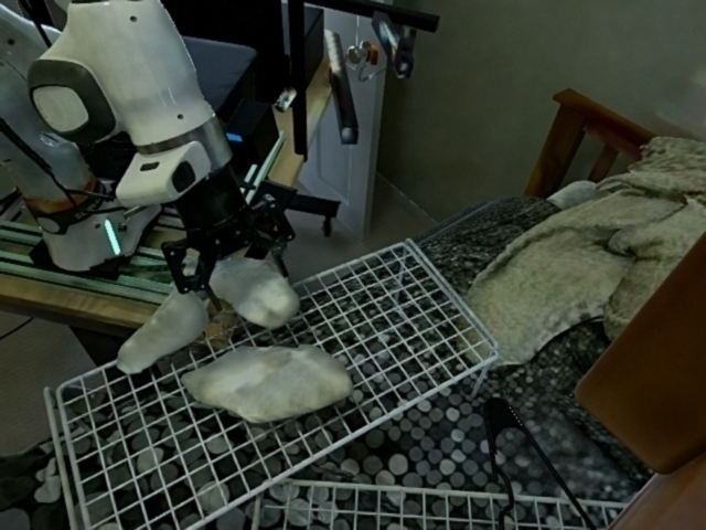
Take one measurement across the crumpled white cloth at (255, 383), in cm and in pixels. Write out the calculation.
Actual size ≈ 18.7 cm
Edges: (193, 397), (342, 364)
Size in pixels = √((342 - 193)² + (397 - 364)²) = 153 px
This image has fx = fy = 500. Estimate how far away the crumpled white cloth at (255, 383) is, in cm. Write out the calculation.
Depth = focal length · actual size / size in pixels = 500 · 18.7 / 153 = 61.1 cm
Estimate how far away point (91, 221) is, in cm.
88.2
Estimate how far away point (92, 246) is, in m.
0.909
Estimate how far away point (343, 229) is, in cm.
218.5
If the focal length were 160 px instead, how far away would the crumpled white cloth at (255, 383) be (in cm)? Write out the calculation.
Depth = focal length · actual size / size in pixels = 160 · 18.7 / 153 = 19.6 cm
